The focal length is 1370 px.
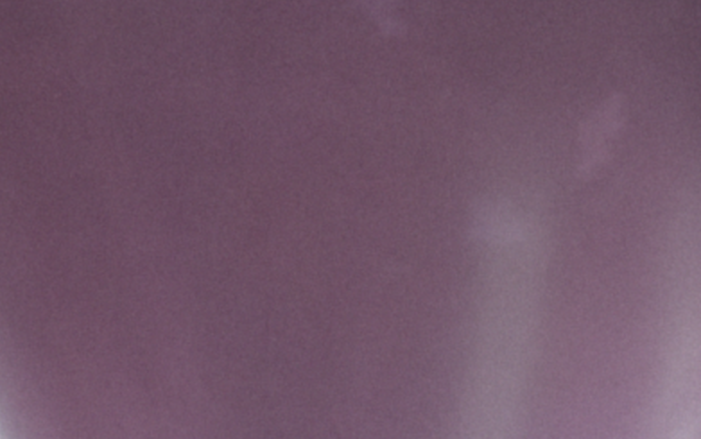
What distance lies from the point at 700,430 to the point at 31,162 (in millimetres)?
39

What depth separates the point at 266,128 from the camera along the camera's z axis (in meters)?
0.06

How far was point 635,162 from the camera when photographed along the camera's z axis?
0.06 meters

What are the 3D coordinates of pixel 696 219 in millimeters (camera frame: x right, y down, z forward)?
(17, 0, 67)

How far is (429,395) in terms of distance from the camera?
6.7cm

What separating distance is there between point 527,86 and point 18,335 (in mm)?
30

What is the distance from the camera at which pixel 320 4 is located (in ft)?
0.20

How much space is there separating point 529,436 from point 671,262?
0.037 feet

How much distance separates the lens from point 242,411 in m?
0.07

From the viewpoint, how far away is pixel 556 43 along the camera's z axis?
2.40 inches

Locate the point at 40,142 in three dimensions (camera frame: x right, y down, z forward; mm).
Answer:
(-15, -4, 66)

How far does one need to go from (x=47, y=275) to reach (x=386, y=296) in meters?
0.02

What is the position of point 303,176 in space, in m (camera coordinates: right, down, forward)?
(-0.002, -0.002, 0.062)

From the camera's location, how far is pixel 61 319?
0.07 m

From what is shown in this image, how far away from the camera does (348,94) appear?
61 millimetres

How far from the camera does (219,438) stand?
6.9 cm
